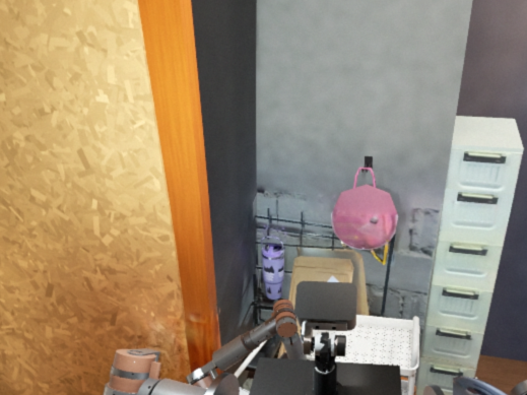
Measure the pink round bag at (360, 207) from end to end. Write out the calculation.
Actual size ≈ 22.7 cm
Opposite edges: (339, 196), (395, 226)
Size in the image = sqrt((395 - 339)^2 + (226 - 196)^2) = 64 px
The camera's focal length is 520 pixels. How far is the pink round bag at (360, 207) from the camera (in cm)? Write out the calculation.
Distance from the camera = focal length * actual size / size in the image = 520 * 22.7 / 64 = 184.4 cm
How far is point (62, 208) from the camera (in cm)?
154.5
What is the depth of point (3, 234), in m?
1.64
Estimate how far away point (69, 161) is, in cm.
146.4
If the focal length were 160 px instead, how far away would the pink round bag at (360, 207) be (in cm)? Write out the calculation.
Distance from the camera = focal length * actual size / size in the image = 160 * 22.7 / 64 = 56.8 cm
